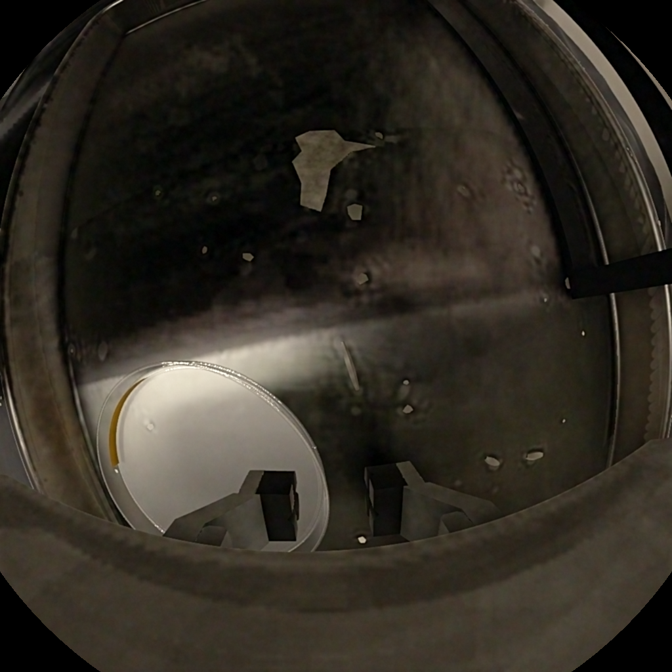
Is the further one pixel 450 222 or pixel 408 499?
pixel 450 222

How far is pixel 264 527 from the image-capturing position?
0.06 metres

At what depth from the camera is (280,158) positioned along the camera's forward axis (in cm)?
8.8

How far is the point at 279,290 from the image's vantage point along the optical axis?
9.0cm

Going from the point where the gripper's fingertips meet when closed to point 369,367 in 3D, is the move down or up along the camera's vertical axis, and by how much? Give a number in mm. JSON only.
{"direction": "up", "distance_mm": 39}

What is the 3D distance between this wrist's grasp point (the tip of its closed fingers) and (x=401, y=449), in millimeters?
27

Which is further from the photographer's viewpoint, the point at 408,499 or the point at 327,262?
the point at 327,262

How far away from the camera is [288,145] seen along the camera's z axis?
8.8 centimetres

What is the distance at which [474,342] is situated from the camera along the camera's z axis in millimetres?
92

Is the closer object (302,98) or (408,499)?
(408,499)

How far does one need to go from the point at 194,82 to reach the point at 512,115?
0.504 ft

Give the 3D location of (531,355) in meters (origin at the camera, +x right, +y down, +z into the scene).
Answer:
(0.077, 0.008, 0.093)

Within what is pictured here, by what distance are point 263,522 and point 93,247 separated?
12.6cm

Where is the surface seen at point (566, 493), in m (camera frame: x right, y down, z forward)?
(0.046, 0.031, 0.037)

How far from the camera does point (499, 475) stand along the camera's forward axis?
0.09m

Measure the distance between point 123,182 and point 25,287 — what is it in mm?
64

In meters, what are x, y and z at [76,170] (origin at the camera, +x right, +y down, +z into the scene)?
(-0.136, -0.087, 0.085)

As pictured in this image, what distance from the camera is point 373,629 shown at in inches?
0.75

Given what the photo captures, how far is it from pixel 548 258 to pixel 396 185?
70mm

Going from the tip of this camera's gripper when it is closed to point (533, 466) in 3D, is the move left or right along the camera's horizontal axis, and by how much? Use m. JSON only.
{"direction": "right", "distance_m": 0.089}

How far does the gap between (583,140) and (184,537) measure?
0.701ft

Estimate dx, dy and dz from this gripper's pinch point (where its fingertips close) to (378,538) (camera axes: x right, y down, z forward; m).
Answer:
(0.019, 0.033, 0.008)

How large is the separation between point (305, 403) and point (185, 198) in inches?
3.45

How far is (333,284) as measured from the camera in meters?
0.09

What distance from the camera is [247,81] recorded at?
8.6cm
